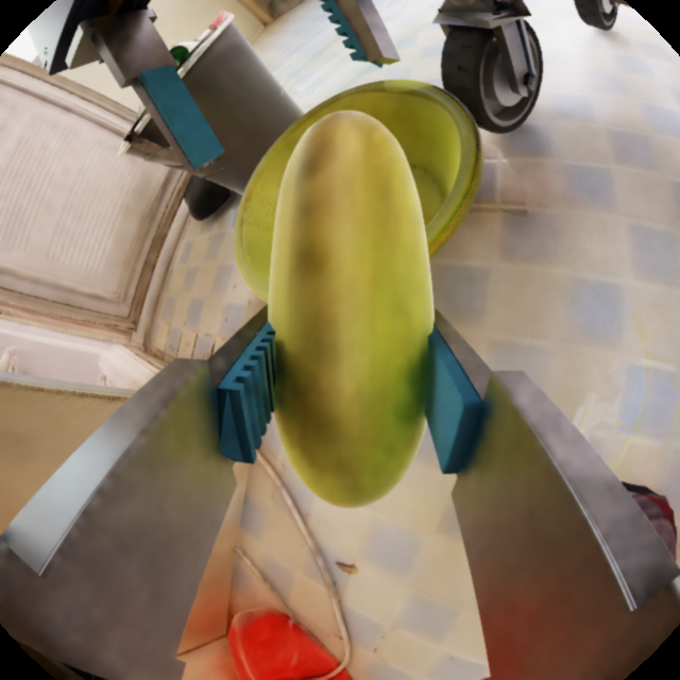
> Please tell me whether the spot at pixel (11, 261) or the red plastic bag seen at (274, 652) is farther from the camera.
the spot at pixel (11, 261)
> Is distance camera to the spot at pixel (494, 408) smaller than 8.4 centimetres?
yep
> Please determine how far apart the green squash seen at (346, 174) and the red plastic bag seen at (274, 652) are.
56.6 centimetres
